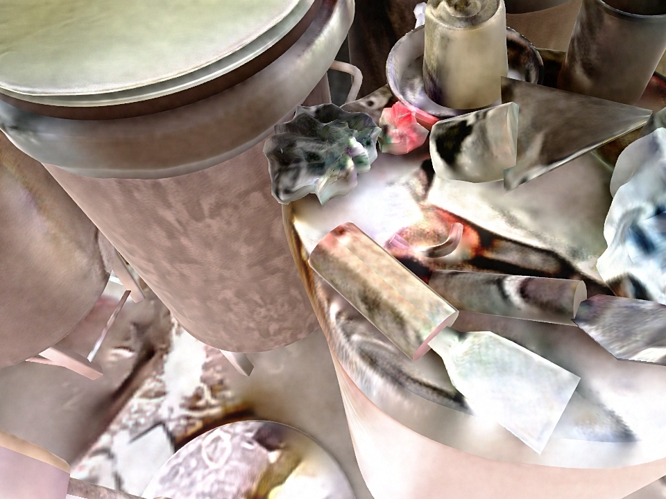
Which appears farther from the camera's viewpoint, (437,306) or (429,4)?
(429,4)

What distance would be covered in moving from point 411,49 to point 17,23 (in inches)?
14.68

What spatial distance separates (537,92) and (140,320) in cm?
110.0

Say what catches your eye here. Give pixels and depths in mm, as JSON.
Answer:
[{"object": "crumpled red ornament", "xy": [406, 129], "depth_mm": 440}]

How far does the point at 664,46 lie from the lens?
39.9 cm

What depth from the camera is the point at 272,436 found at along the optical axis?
1.067m

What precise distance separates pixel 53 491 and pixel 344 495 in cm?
65.9

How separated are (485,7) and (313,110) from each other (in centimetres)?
16.0

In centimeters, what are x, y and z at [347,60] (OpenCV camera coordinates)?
(3.5, -43.2, 122.6)

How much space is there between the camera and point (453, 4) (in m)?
0.431

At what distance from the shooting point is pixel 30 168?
0.841m

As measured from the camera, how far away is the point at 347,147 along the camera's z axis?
398 mm

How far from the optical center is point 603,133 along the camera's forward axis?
0.335 m

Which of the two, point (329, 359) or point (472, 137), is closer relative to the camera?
point (472, 137)

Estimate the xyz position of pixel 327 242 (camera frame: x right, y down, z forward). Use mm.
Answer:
(-3, -4, 366)

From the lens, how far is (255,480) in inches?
39.96

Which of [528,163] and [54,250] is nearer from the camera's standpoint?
[528,163]

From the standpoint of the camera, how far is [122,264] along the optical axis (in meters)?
1.176
